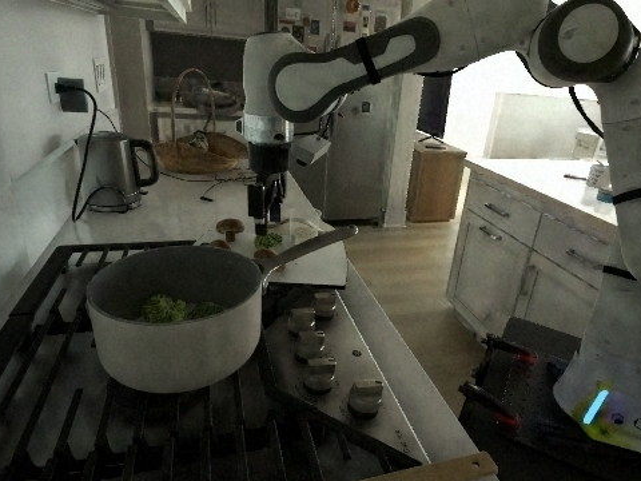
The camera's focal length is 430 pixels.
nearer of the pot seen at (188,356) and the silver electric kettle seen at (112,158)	The pot
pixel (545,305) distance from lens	167.9 cm
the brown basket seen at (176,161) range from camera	151.5 cm
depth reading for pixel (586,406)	69.9 cm
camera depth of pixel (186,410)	56.4 cm
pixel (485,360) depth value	96.7 cm
